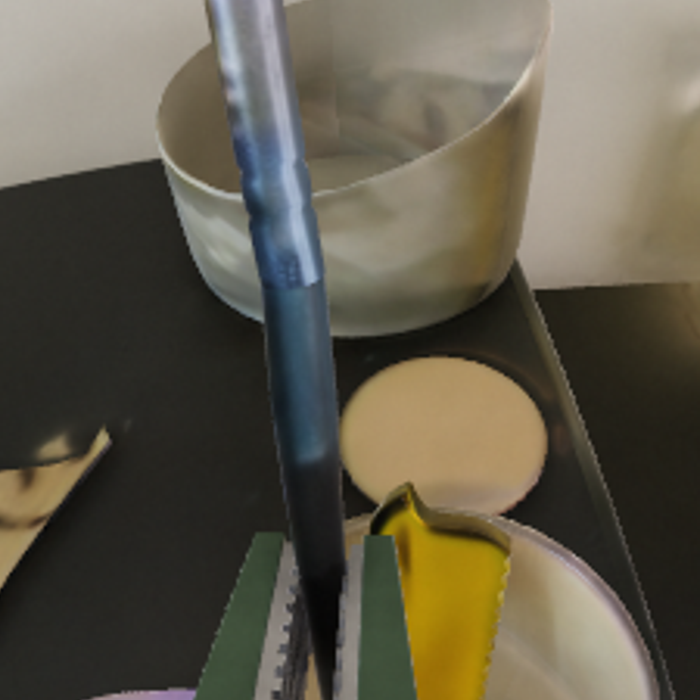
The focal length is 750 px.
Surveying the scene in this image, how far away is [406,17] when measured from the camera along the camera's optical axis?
371 millimetres

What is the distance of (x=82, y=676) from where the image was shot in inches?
8.74

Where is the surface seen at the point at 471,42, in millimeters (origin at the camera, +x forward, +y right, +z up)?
(358, 59, 157)

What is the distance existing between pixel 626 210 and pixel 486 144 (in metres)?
0.314

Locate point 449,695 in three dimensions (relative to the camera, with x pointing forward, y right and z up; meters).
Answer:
(0.148, 0.021, -0.073)

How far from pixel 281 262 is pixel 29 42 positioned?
1.351 ft

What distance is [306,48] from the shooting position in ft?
1.269

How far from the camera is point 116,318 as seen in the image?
0.345 metres

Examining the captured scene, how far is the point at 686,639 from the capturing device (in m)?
0.366

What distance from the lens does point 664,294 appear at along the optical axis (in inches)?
22.35

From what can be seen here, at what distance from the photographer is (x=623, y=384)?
1.644 feet

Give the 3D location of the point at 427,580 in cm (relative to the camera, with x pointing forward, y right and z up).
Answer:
(14.3, 1.5, -4.5)

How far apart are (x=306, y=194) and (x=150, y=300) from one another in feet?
0.947

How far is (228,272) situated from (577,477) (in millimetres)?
164

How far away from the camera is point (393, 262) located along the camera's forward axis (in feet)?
0.953

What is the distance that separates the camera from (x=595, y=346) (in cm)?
52.7
